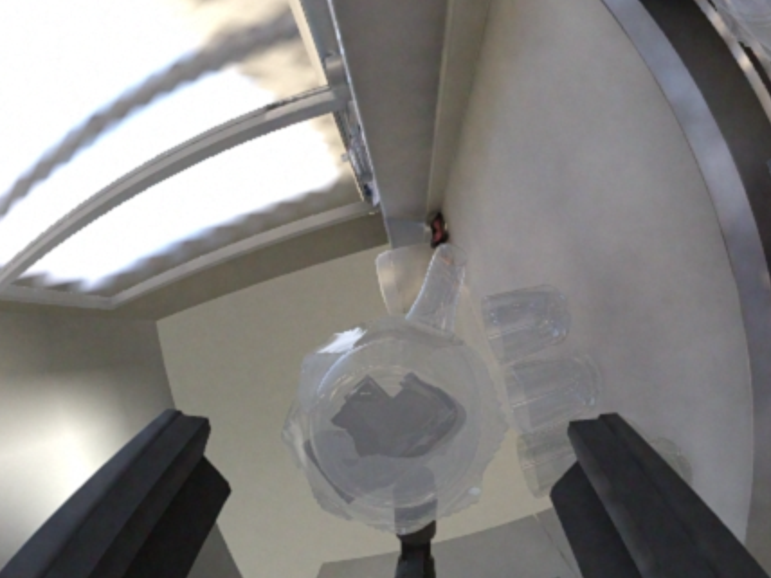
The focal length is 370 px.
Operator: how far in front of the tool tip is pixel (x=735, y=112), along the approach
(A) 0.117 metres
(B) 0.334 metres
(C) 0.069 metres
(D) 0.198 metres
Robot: (C)
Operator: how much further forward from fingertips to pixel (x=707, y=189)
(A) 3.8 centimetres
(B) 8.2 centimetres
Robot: (B)
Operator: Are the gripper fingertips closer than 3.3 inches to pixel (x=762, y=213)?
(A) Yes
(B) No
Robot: (B)
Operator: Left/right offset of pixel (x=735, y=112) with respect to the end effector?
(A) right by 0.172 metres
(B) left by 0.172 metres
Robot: (A)
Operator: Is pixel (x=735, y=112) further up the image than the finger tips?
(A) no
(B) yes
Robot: (B)
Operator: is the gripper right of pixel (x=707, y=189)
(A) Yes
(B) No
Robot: (B)
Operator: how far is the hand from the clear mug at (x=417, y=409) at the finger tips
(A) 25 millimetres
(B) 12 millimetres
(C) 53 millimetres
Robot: (B)
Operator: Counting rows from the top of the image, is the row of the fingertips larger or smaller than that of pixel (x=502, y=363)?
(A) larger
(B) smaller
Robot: (A)
